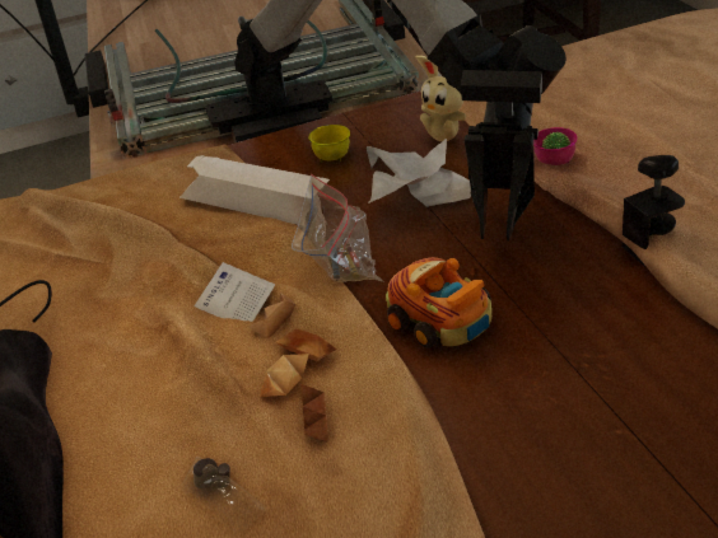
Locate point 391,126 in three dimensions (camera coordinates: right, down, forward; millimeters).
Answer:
(49, -214, 1552)

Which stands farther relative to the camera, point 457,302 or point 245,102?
point 245,102

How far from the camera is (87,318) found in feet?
4.02

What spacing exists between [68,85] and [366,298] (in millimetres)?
1011

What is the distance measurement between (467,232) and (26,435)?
58.5 cm

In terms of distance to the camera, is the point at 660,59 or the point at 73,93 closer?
the point at 660,59

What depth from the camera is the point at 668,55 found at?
1.64 meters

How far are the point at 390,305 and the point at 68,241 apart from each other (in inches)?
18.87

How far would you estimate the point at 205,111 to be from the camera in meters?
1.69

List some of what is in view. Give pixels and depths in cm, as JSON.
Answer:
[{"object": "black bag", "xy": [0, 411], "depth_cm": 100.7}, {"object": "white crumpled paper", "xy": [437, 190], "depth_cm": 138.2}, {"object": "long white box", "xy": [261, 193], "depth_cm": 135.9}, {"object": "orange toy", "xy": [430, 305], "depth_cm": 111.1}]

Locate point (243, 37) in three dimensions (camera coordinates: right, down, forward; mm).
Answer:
(-175, -353, 1575)

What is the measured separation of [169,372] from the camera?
111.8cm

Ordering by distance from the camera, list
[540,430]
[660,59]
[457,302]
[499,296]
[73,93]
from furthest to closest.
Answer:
[73,93] → [660,59] → [499,296] → [457,302] → [540,430]

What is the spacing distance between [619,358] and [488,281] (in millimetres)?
196

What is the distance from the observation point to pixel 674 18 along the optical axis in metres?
1.75

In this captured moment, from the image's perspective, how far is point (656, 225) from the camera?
3.914 feet

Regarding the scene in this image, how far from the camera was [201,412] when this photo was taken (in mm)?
1071

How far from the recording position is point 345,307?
3.905 feet
